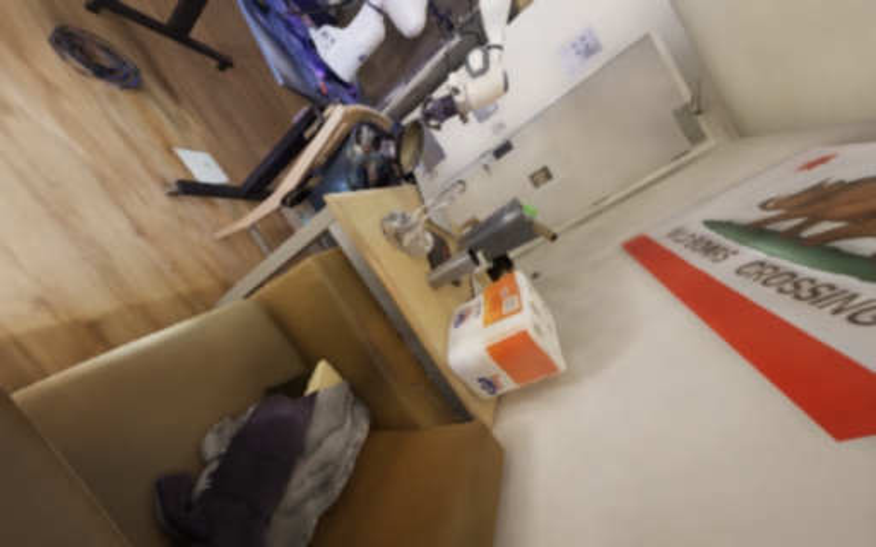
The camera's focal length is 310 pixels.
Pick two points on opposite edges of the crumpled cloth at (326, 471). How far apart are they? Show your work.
Physical span: about 12.3 cm
Edge pixels: (297, 460), (347, 480)
Span in pixels = sqrt((347 - 297)^2 + (480 - 460)^2) = 54 px
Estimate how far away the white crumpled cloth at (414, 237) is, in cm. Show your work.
Physical span: about 20.1 cm
Edge pixels: (390, 213), (429, 252)
Span in pixels = sqrt((429 - 390)^2 + (252 - 213)^2) = 55 px
Distance = focal length * physical span / span in pixels = 310 * 20.1 / 55 = 113.3 cm
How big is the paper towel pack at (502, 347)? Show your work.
Physical span: about 34.2 cm
Edge pixels: (482, 290), (517, 387)
Span in pixels = sqrt((517 - 482)^2 + (387 - 290)^2) = 103 px
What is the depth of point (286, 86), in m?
1.00
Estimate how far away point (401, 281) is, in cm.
99.8
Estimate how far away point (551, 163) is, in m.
2.73
